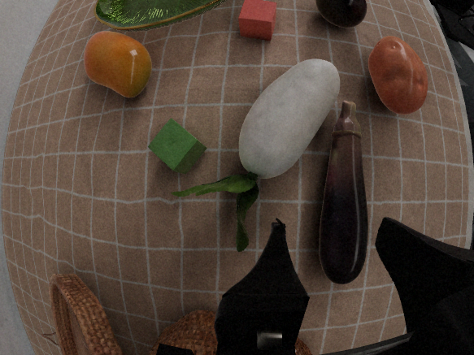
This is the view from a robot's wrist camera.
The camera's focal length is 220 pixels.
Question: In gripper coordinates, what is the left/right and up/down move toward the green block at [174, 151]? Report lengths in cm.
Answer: It's 11.4 cm to the left and 3.1 cm up.

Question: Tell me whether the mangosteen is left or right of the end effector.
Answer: Right, as far as I can tell.

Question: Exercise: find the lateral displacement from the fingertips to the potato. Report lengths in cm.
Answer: Something like 8.9 cm to the right.

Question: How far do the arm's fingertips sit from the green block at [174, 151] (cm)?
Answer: It measures 13.8 cm.

